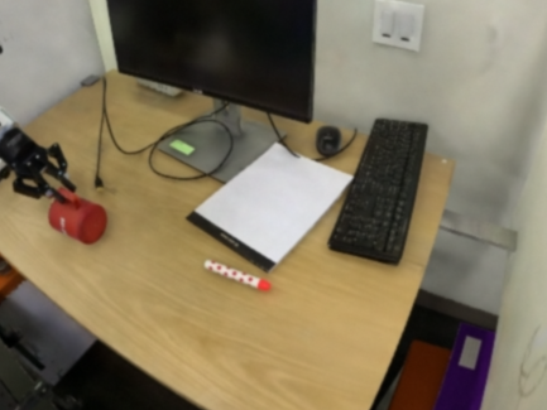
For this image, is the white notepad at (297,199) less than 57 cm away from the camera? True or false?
False.
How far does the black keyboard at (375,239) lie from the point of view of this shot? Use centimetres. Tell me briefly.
74.7 cm or so.
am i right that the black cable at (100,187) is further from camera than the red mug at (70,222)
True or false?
True.
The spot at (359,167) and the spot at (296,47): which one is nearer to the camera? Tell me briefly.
The nearer one is the spot at (296,47).
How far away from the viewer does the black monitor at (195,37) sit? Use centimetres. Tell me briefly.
Estimated at 76.0 cm.
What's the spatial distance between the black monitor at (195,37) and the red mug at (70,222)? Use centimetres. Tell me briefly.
Just about 44.1 cm.
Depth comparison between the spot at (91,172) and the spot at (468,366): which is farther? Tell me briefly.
The spot at (91,172) is further.
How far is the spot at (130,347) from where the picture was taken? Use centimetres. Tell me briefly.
Looks like 62.7 cm.
